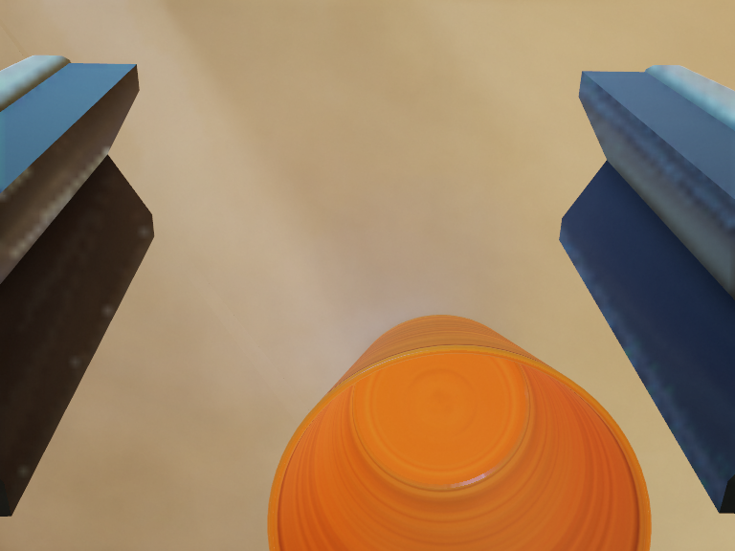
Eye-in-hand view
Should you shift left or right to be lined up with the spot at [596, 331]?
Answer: right
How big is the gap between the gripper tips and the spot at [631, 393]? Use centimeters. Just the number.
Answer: 17.1
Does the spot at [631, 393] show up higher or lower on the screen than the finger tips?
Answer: lower
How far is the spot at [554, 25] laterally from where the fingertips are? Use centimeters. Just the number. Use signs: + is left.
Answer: -5.7
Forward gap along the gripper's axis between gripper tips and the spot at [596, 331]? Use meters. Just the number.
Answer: 0.110
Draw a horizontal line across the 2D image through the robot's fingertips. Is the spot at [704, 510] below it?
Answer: yes
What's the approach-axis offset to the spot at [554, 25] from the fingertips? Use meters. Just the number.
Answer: 0.136
